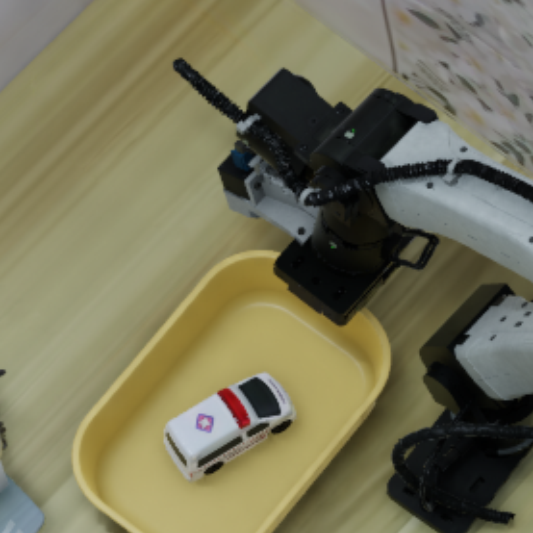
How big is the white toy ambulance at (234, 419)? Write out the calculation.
True size ≈ 10.1 cm
Edge pixels: (171, 457), (286, 390)
Size in the image = sqrt((286 - 171)^2 + (457 - 390)^2) = 133 px
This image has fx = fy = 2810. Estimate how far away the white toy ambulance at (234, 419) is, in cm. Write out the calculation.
Distance from the camera = focal length * true size / size in the image = 2810 * 10.1 / 133 = 213.4 cm
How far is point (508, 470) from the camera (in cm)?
211.0
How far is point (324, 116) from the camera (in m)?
1.953
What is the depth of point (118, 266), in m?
2.218
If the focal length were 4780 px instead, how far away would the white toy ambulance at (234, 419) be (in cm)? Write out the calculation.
Distance from the camera = focal length * true size / size in the image = 4780 * 10.1 / 133 = 363.0 cm
